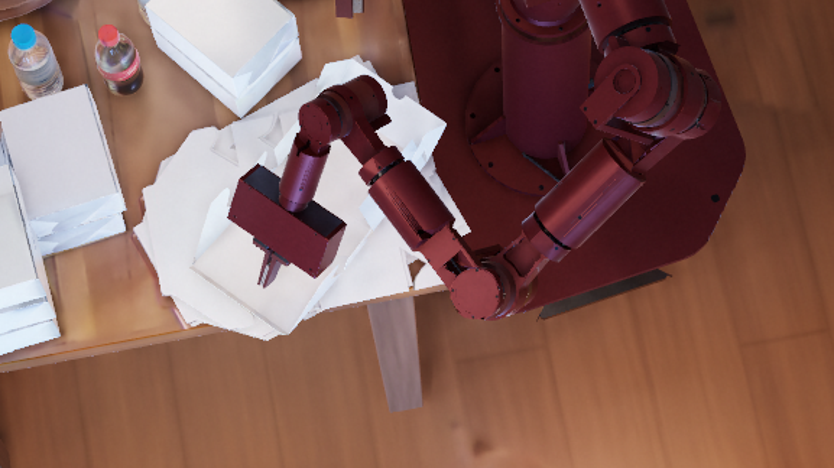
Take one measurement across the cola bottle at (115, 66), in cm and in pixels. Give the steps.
Physical size ≈ 5.5 cm
Opposite edges: (100, 71), (139, 59)
Apparent size = √((139 − 100)² + (71 − 59)²) = 41 px
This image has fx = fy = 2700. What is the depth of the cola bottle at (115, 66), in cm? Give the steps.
Depth = focal length × physical size / apparent size = 2700 × 5.5 / 41 = 362.2 cm
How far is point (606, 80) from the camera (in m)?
3.103
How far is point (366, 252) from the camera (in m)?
3.583
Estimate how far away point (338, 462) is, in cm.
426.1
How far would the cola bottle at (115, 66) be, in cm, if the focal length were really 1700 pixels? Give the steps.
Depth = focal length × physical size / apparent size = 1700 × 5.5 / 41 = 228.0 cm
